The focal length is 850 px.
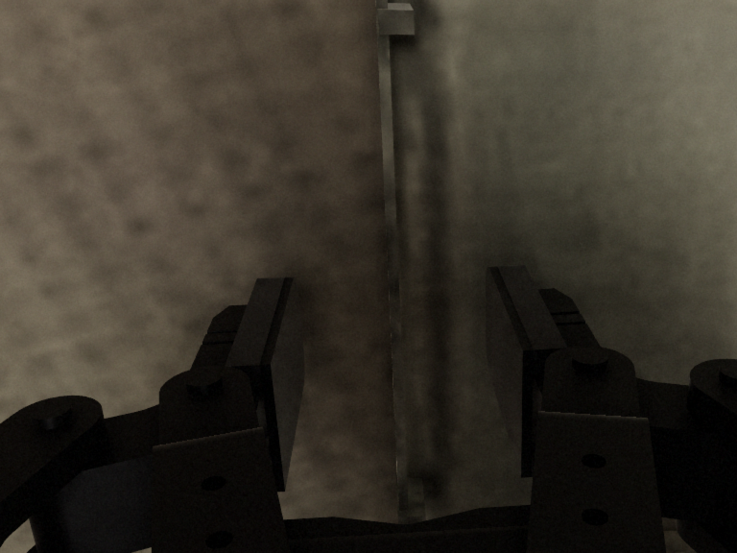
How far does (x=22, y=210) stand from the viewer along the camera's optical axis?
6.80 inches

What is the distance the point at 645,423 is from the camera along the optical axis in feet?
0.299

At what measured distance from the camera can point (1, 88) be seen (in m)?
0.164

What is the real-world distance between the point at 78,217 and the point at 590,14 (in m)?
0.107

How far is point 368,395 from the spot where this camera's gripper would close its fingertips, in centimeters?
3.8

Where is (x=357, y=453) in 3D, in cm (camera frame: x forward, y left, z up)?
(19.5, 0.2, -4.1)

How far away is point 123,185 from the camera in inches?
6.72

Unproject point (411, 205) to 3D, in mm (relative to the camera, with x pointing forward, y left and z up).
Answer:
(169, -9, 14)

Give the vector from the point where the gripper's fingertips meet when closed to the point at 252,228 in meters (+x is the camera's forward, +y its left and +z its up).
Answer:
(0.019, 0.028, 0.020)

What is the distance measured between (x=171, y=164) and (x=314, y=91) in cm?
3.2

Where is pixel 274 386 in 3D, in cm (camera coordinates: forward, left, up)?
(12.6, 1.4, -1.6)

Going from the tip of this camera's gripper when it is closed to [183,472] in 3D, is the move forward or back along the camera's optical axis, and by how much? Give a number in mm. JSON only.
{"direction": "back", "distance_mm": 67}

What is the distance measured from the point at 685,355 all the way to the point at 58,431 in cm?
13.1

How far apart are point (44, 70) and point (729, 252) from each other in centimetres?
14.0

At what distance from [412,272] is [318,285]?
0.066ft

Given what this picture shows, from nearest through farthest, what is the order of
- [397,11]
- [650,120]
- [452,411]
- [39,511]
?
[39,511] < [397,11] < [650,120] < [452,411]

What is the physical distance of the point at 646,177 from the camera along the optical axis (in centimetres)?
16.7

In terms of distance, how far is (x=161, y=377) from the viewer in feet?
0.614

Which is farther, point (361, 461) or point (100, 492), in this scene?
point (361, 461)

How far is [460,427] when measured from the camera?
0.620 feet

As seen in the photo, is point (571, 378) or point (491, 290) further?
point (491, 290)

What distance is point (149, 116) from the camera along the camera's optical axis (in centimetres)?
16.5

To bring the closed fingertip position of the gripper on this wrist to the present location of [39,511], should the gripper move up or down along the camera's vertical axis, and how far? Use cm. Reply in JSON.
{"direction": "down", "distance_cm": 1.9}

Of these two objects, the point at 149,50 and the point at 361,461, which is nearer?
the point at 149,50

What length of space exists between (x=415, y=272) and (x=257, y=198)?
0.116 feet

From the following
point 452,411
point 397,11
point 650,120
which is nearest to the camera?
point 397,11

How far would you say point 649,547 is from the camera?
73mm
